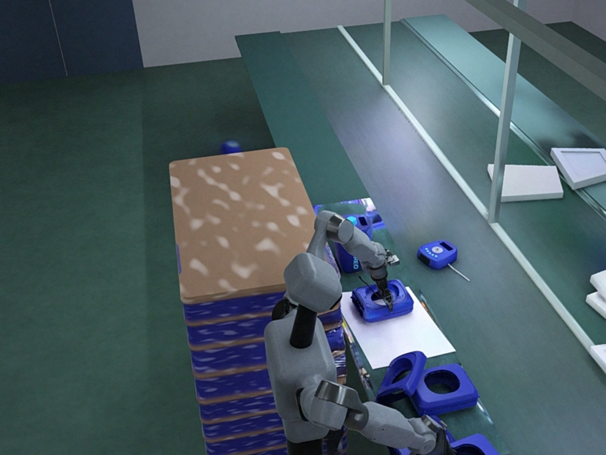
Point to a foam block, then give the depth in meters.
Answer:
(583, 167), 3.919 meters

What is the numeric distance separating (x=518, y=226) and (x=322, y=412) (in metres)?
2.142

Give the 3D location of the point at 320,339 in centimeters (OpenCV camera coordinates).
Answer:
(5.6, 36.1, 227.9)

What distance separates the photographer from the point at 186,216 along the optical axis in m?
3.097

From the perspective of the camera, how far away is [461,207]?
12.285ft

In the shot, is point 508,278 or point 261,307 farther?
point 508,278

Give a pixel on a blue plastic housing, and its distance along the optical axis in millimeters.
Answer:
(463, 396), 2516 millimeters

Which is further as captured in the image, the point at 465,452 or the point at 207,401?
the point at 207,401

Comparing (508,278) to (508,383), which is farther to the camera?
(508,278)

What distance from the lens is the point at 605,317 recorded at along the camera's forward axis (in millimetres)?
2969

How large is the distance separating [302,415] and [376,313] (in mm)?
911

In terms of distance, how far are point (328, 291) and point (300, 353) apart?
0.937ft

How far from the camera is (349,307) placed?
306.6 centimetres

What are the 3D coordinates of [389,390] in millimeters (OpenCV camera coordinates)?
(308, 583, 2532)

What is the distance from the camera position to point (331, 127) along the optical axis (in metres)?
4.559

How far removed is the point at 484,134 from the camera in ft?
14.535

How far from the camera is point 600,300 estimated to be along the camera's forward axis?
3.020 meters

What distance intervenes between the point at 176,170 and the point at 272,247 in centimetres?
84.2

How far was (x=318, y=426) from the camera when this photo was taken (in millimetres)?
2365
